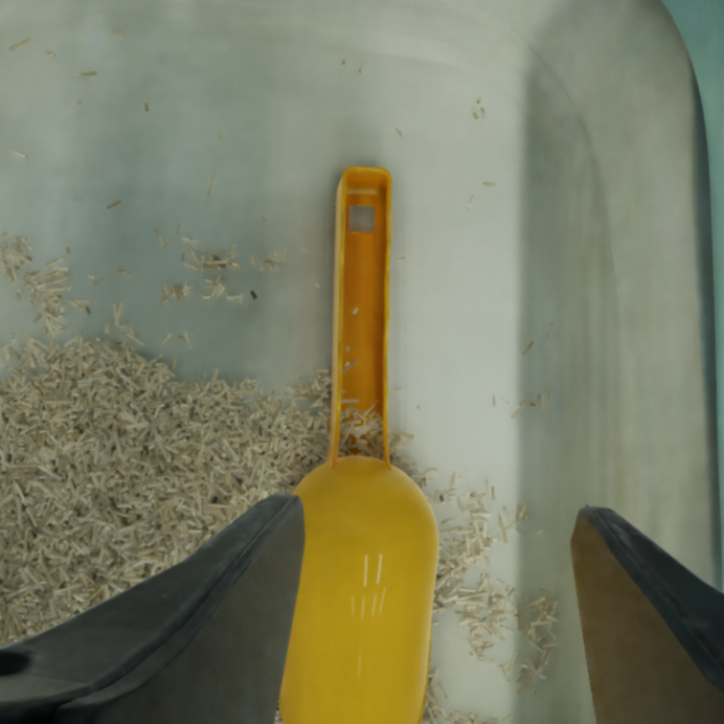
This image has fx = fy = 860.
What is the Euclidean distance between the yellow litter scoop located at 346,574 and the spot at 284,87 in inches? Roughly is fine. Format: JSON
=> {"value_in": 8}
Estimate the camera's range to the yellow litter scoop located at 346,574. I need it in inches. Roughly is fine. Format: JSON
=> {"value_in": 11}
Is the spot at 200,581 or the spot at 458,40 the nearer one? Format: JSON
=> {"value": "spot at 200,581"}
